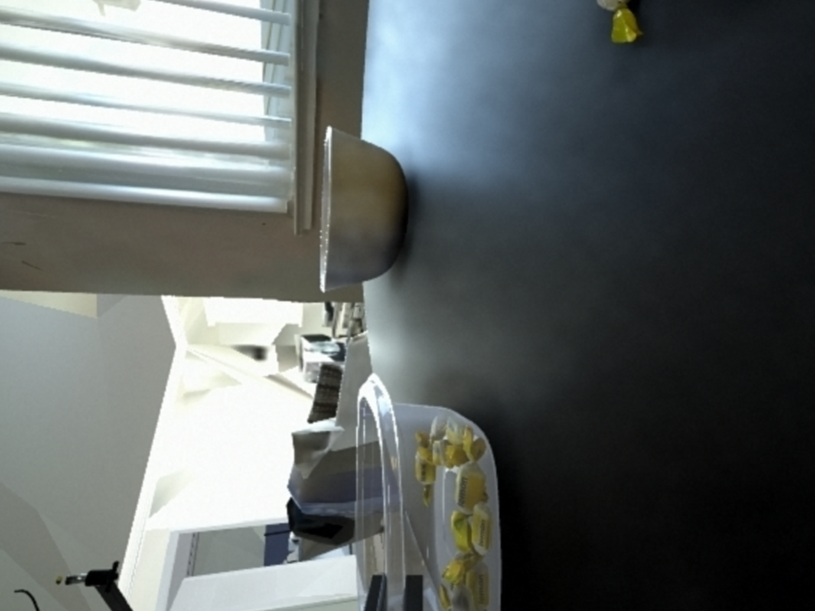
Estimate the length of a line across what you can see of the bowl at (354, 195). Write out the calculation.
Physical span: about 13.2 cm
Edge pixels: (362, 282), (367, 141)
Span in pixels = sqrt((367 - 362)^2 + (282 - 141)^2) = 141 px
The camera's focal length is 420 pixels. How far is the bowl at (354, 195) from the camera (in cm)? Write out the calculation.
Depth = focal length * physical span / span in pixels = 420 * 13.2 / 141 = 39.3 cm
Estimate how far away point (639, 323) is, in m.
0.13
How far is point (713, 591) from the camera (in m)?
0.11
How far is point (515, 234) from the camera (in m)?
0.21
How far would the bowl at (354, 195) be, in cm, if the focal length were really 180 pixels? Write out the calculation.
Depth = focal length * physical span / span in pixels = 180 * 13.2 / 141 = 16.9 cm
